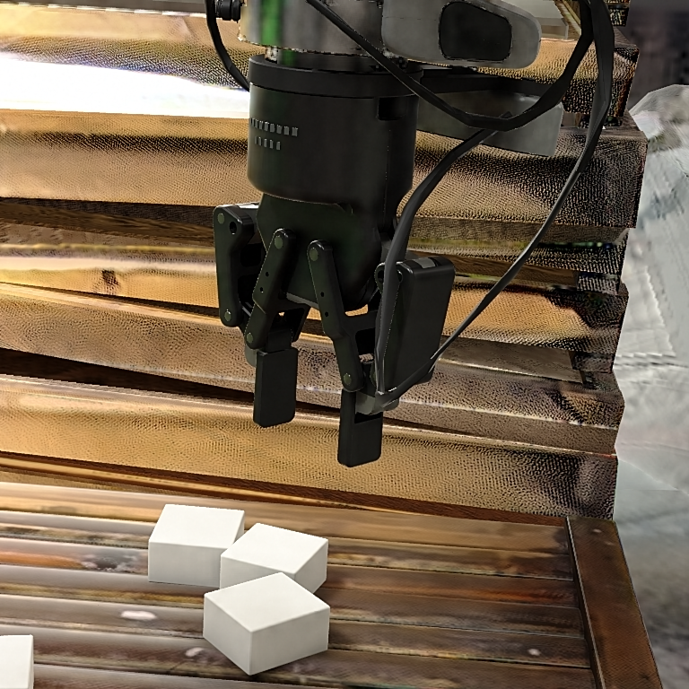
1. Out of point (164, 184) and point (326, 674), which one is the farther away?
point (164, 184)
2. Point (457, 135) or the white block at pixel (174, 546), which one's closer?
point (457, 135)
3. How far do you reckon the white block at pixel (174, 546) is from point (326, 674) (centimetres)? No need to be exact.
12 cm
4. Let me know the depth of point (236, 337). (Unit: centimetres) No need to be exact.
92 cm
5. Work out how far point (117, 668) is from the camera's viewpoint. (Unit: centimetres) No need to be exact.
73 cm
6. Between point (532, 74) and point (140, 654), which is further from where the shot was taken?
point (532, 74)
